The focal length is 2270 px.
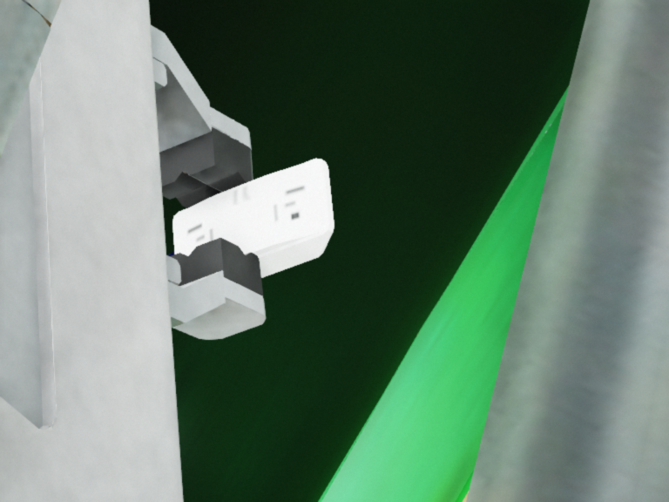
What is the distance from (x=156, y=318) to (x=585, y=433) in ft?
0.421

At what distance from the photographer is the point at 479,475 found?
522 millimetres

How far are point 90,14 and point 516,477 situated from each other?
149mm

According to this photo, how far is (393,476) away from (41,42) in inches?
12.33

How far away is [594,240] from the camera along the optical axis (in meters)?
0.528

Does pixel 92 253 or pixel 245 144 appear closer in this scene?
pixel 92 253

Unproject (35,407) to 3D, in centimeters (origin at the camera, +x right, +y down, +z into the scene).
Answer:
(-5.3, 2.8, 40.4)

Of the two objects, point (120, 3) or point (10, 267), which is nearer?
point (10, 267)

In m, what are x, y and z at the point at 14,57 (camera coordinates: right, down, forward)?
(-0.038, -0.023, 0.272)

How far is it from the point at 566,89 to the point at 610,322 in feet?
0.295

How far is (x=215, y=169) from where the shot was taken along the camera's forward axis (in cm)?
49.4

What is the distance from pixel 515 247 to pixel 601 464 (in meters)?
0.078

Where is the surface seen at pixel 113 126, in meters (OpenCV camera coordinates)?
(-0.044, -0.024, 0.447)

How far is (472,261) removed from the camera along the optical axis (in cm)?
58.7

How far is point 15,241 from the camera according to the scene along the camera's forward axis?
414mm

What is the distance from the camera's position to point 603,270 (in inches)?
20.81

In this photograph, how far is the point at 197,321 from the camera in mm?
489

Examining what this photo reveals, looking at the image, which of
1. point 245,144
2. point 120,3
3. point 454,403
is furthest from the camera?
point 454,403

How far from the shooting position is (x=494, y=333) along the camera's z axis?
0.576 m

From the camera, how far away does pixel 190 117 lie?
494mm

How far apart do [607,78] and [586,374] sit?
0.070 metres

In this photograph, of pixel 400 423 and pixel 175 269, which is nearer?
pixel 175 269

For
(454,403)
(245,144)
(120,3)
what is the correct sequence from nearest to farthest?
(120,3)
(245,144)
(454,403)
